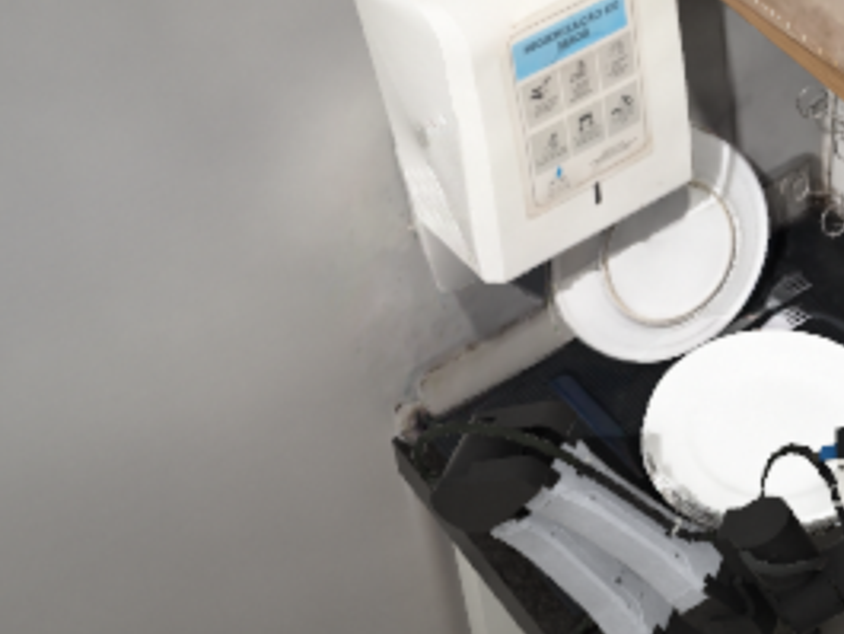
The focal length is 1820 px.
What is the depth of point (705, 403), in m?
2.02
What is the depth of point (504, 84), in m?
1.66
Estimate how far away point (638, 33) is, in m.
1.73
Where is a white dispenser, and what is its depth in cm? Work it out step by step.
Pixel: (546, 1)
Endpoints: (395, 136), (681, 32)
Size in pixels = √((681 − 395)² + (136 − 32)²) = 304 px
Actual size ≈ 29.5 cm
Depth = focal length × actual size ÷ size in pixels = 1820 × 29.5 ÷ 304 = 176.6 cm
